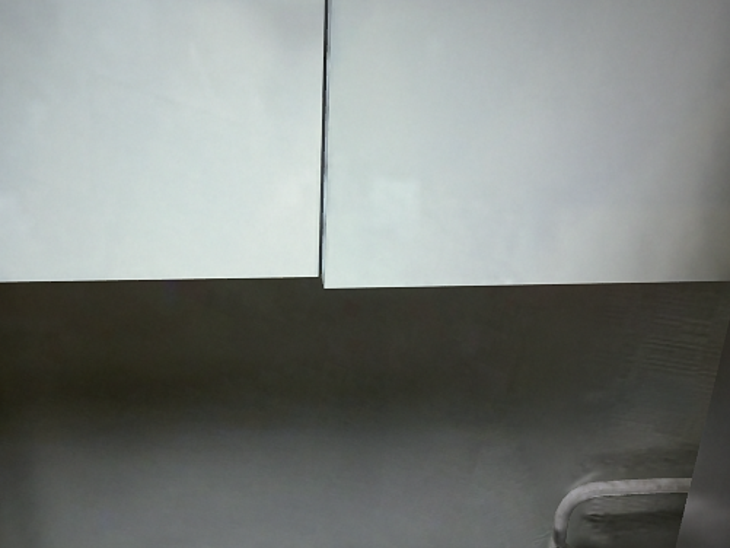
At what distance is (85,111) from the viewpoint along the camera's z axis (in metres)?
0.48

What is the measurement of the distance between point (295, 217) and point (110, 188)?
119mm

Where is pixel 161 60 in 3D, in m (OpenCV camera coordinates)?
(-0.123, -0.129, 0.473)

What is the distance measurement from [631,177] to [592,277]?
0.08 m

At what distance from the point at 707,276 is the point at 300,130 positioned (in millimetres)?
324

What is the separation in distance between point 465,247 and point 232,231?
0.16 metres

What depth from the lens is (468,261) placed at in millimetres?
554

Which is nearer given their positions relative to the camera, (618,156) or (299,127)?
(299,127)

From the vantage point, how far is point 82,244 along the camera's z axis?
20.05 inches

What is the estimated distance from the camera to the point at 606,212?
0.56 metres

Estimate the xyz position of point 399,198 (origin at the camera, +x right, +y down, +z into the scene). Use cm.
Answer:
(2.4, -5.1, 52.9)

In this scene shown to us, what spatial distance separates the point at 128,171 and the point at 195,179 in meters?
0.04

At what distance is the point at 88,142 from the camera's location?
0.48 meters

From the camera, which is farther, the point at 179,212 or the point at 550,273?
the point at 550,273

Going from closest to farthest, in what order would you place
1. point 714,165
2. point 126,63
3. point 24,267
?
point 126,63 < point 24,267 < point 714,165

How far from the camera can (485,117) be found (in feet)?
1.69

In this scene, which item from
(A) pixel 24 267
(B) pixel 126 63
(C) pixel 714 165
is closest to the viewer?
(B) pixel 126 63

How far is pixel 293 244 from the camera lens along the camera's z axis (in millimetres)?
530

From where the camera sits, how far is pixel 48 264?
0.51 meters

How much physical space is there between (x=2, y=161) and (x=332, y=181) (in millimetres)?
205

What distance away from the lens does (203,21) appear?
1.536ft

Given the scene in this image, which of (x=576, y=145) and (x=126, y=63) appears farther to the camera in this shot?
(x=576, y=145)

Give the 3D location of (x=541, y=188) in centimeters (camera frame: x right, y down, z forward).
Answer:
(12.2, -5.9, 54.1)
